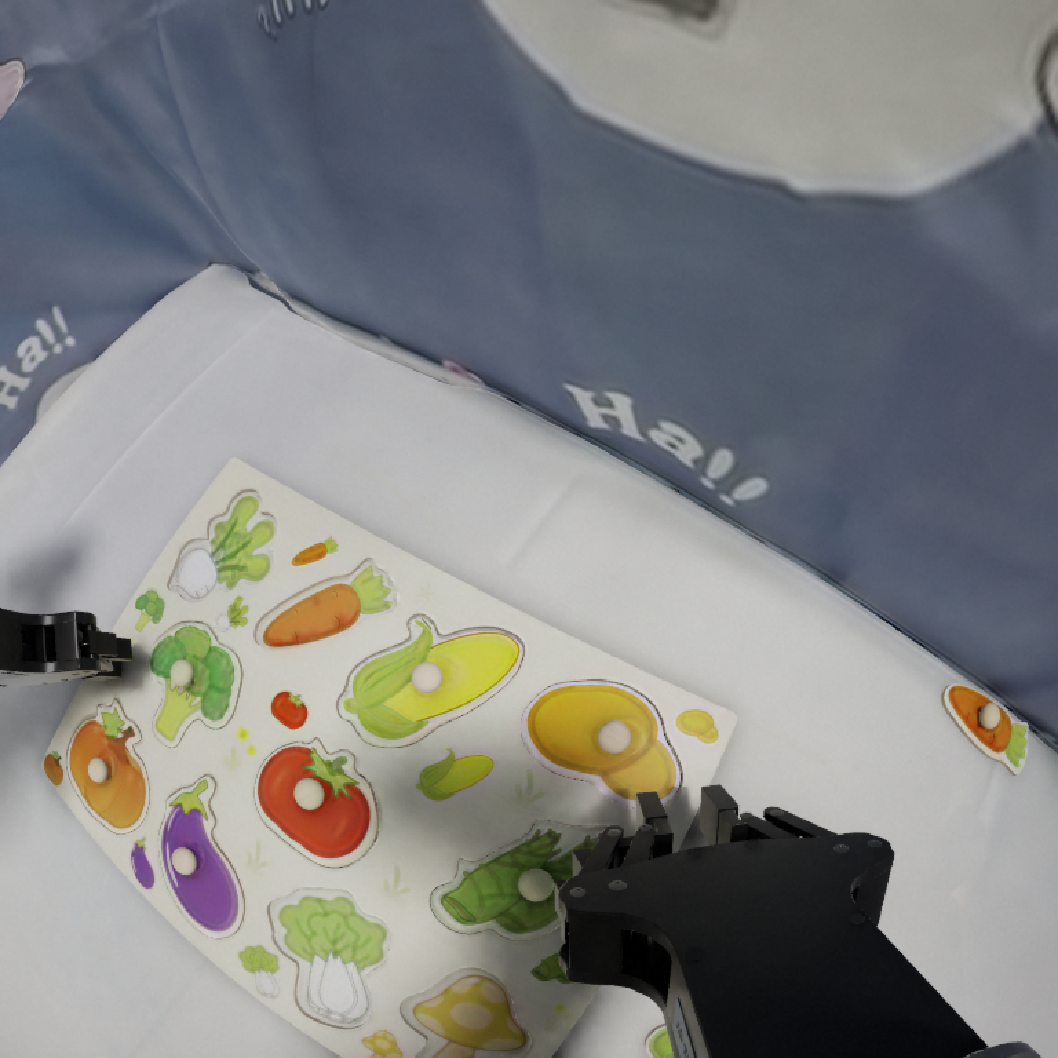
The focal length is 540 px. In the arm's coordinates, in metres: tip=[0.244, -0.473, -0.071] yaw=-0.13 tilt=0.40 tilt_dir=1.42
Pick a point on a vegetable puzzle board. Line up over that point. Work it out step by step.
Vegetable puzzle board: at (266, 544)
Going straight down, the gripper lands at: (665, 809)
Offset right in the picture ≈ -0.189 m
Offset up in the picture ≈ 0.128 m
Picture right, in the arm's axes = (cos(yaw), sin(yaw)) = (cos(-0.13), sin(-0.13)) = (0.992, -0.130)
Picture up, in the arm's axes = (-sin(yaw), cos(yaw)) = (0.130, 0.992)
Move = offset right × picture right + offset up × picture up = -0.189 × (0.992, -0.130) + 0.128 × (0.130, 0.992) = (-0.171, 0.152) m
New position = tip + move = (0.244, -0.473) + (-0.171, 0.152) = (0.073, -0.321) m
Distance to move = √((-0.171)² + 0.152²) = 0.229 m
Lined up before the move (within 0.02 m)? 0.229 ≥ 0.02, so no
